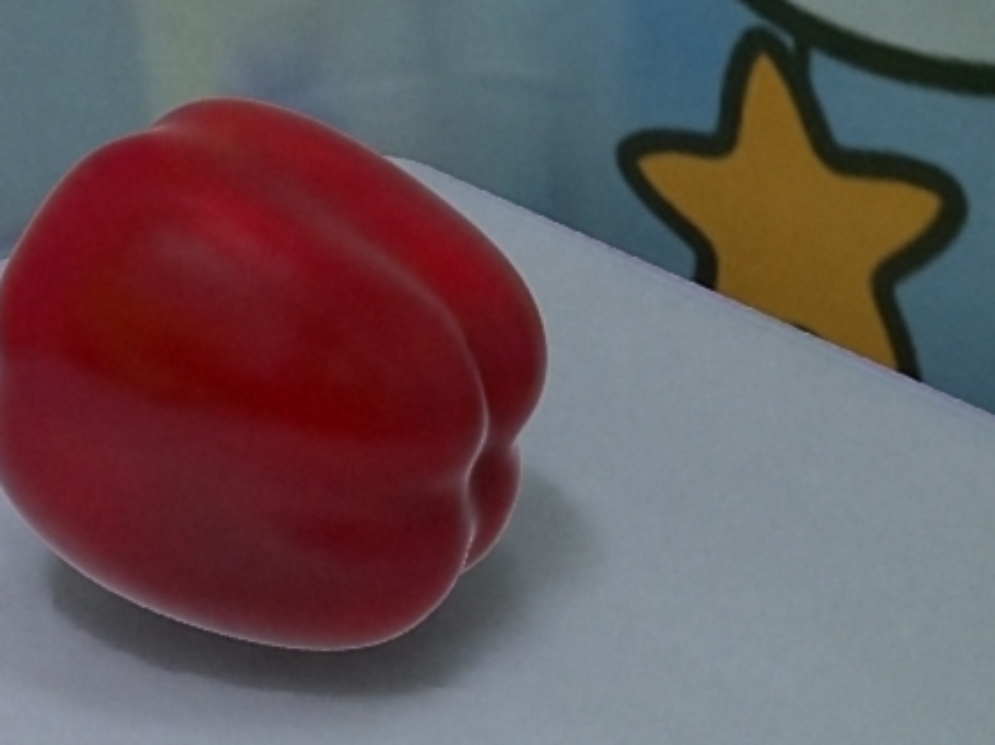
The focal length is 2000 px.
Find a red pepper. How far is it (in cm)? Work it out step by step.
Pixel: (361, 404)
Edge pixels: (11, 253), (515, 505)
Size in pixels = √((515 - 11)² + (505 - 253)²) = 563 px
Physical size ≈ 8.7 cm
Depth = focal length × physical size / size in pixels = 2000 × 8.7 / 563 = 30.9 cm
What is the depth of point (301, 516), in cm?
28.8
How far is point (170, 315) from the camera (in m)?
0.285
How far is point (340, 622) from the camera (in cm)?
29.6
